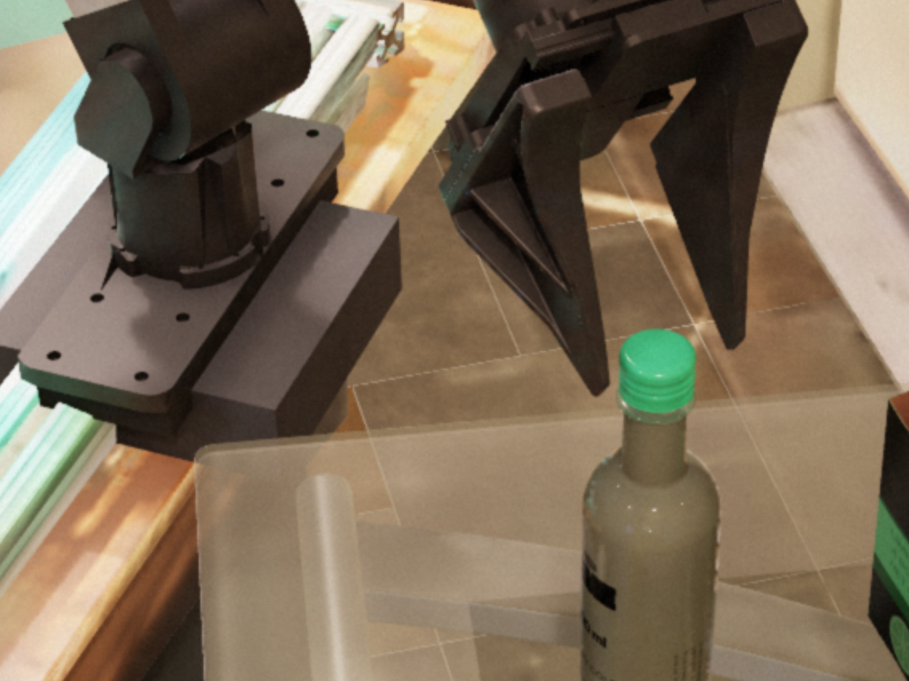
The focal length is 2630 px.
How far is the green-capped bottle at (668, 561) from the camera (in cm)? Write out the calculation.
True size: about 4.7 cm
Edges: (582, 559), (717, 563)
Size in pixels = sqrt((717 - 582)^2 + (563 - 559)^2) = 135 px
Distance from the camera = focal length * true size / size in pixels = 2630 * 4.7 / 135 = 91.6 cm
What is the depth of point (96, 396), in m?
1.077
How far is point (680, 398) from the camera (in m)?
0.867
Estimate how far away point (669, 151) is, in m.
0.886
